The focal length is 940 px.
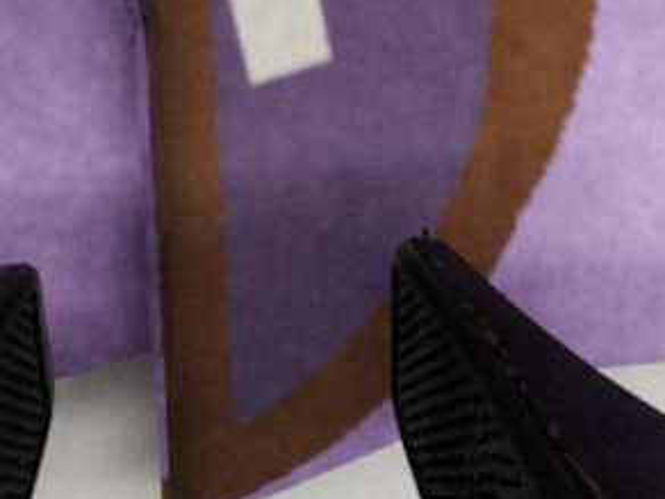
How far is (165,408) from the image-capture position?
147mm

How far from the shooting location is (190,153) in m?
0.13

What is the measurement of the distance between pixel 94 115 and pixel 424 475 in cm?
6.6

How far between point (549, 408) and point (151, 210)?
7.1 cm

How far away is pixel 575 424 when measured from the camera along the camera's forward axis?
78 millimetres

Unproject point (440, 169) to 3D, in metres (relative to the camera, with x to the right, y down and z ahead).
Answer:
(0.016, -0.012, 0.143)

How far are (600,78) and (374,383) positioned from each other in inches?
2.31

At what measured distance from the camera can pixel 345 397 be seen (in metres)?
0.15

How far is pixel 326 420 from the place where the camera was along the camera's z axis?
6.06 inches

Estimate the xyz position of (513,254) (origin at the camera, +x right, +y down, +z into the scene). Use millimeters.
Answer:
(29, 0, 155)

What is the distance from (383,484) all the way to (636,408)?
0.11m

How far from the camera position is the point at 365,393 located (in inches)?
6.09

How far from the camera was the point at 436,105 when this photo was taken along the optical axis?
13.8cm

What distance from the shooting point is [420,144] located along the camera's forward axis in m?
0.14

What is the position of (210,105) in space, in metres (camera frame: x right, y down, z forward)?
(-0.017, -0.019, 0.125)

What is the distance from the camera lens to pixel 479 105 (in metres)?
0.14
